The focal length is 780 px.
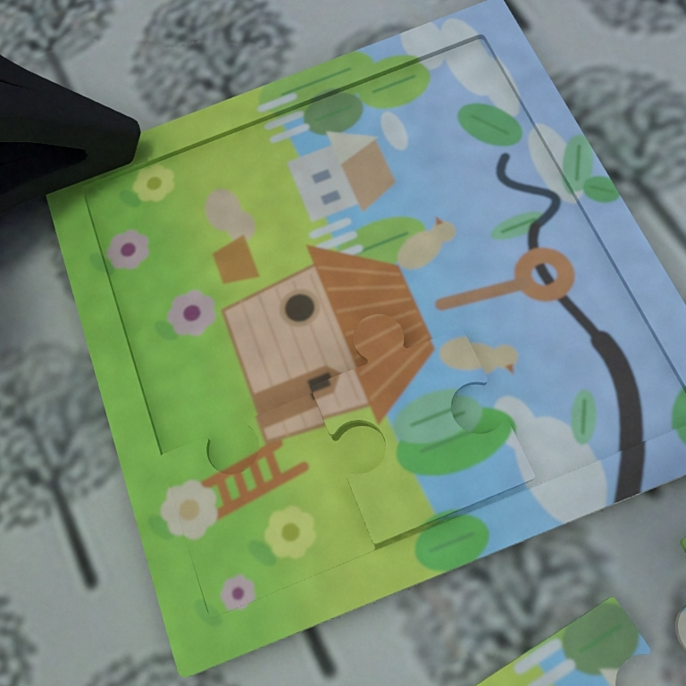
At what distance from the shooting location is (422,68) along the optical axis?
0.232 m

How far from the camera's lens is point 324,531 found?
7.35 inches

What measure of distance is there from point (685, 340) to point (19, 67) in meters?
0.179

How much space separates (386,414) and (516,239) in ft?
0.198

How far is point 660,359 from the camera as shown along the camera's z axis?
0.640ft

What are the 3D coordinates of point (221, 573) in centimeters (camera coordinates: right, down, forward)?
(-2.9, 5.5, 18.6)

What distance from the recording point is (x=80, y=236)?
22.1 cm

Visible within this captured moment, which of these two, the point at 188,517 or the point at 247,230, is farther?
the point at 247,230

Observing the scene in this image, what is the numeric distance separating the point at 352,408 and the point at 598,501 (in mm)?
62

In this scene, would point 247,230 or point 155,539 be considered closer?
point 155,539

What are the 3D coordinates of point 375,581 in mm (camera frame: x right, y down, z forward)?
(8, 55, 182)

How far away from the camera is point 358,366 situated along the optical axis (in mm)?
202

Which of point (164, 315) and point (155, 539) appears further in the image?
point (164, 315)

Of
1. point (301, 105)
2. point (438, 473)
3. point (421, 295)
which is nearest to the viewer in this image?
point (438, 473)

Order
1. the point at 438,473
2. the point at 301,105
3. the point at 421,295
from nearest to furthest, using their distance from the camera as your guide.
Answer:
the point at 438,473
the point at 421,295
the point at 301,105

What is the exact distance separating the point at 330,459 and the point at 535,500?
0.050 meters

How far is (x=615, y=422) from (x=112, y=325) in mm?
132

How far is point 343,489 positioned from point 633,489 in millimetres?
68

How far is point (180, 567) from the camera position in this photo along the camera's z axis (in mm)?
187

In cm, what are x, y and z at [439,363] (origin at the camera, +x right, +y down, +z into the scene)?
(2.4, 0.5, 19.7)

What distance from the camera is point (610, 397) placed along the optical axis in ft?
0.633

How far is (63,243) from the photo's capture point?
22.1 cm

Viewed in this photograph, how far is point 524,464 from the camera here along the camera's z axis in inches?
7.38
